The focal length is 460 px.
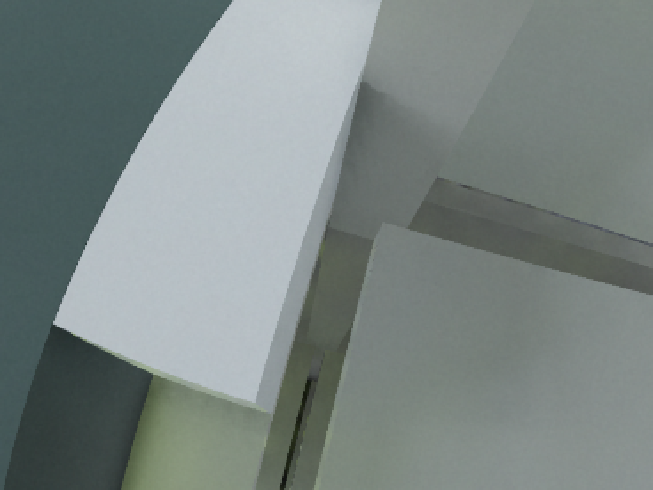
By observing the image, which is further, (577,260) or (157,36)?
(577,260)

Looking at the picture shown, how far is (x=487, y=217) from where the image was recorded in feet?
0.70

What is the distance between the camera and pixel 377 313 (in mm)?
160

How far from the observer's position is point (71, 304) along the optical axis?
0.08 metres

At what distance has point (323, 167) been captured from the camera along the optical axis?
0.10 metres

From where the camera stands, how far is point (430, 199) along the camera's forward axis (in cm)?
21.4

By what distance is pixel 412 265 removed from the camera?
168 millimetres

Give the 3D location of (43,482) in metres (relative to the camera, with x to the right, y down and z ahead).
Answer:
(-0.066, 0.054, 0.082)

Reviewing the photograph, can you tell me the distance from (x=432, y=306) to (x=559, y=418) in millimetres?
66

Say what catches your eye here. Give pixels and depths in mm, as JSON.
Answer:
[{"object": "white block", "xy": [245, 134], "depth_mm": 101}]

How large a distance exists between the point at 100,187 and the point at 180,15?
0.06m

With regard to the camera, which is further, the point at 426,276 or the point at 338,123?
the point at 426,276

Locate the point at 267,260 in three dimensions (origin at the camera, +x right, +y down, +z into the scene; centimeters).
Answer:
(-1.2, 0.3, 9.0)

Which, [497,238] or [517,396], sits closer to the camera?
[517,396]

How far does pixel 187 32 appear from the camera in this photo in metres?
0.11

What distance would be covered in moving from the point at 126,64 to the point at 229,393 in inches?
3.33

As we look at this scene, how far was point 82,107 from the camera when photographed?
0.10 m
